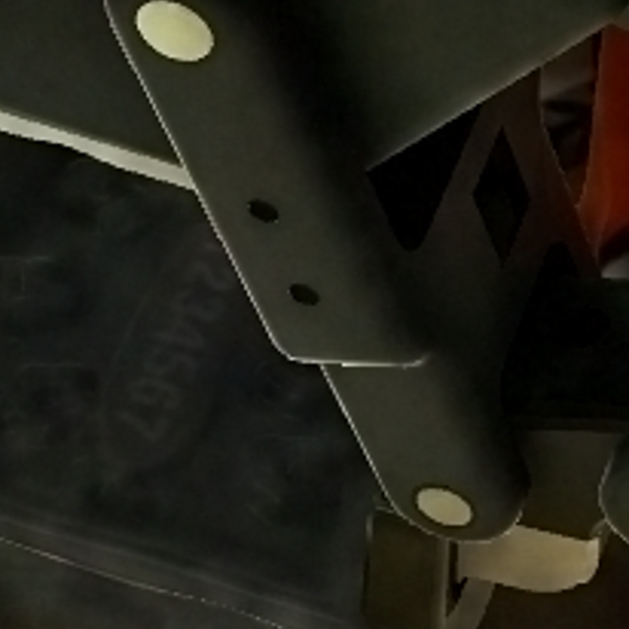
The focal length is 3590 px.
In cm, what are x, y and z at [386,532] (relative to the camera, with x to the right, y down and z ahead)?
(0.6, 1.8, 30.0)

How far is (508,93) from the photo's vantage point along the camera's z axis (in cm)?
28.5

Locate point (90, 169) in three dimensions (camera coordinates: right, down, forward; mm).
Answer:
(-22, -14, 345)

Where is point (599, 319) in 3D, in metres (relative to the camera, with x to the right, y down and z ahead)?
(0.023, 0.000, 0.291)

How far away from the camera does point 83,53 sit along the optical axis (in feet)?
0.88

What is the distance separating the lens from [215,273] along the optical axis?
337 mm

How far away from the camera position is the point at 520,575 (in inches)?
11.98

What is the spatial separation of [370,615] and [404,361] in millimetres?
44

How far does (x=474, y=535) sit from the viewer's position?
29.3 cm

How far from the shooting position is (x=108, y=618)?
12.77 inches

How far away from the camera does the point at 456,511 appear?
0.29 metres

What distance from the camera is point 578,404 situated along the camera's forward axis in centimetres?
28.6

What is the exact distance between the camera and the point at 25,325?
333 mm
